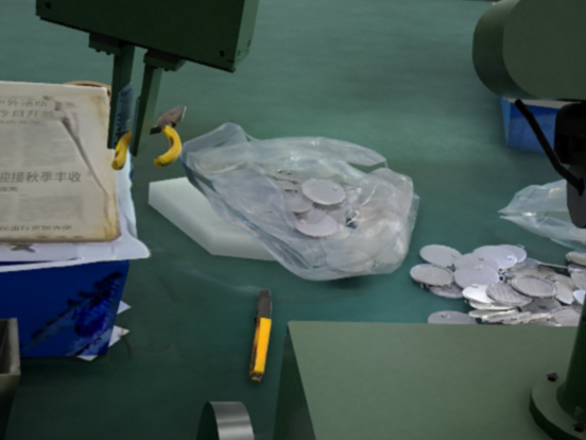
Estimate the camera's range to the yellow handled pliers @ <172, 118>. Answer in inches. Roughly is fine.

43 inches.

Estimate the camera's range to the point at <125, 239>. Answer in inches. Roughly is fine.

41 inches.

Estimate the camera's range to the metal disc @ <495, 290>. Answer in inches. Roughly is fine.

47 inches.

Estimate the camera's range to the point at <3, 188>. Answer in inches. Roughly is fine.

43 inches.

Estimate the camera's range to the point at <82, 243>. Answer in inches. Roughly is fine.

41 inches.

Estimate the camera's range to the point at <501, 289>. Answer in inches. Roughly is fine.

47 inches.

Does the camera see the point at <67, 214> at a greater distance than the point at <449, 253>? (Y/N)

N

Report the point-to-point distance between the point at <449, 253> and the metal disc @ <495, 290>. Answer in inches. Roughly is fine.

~4 inches

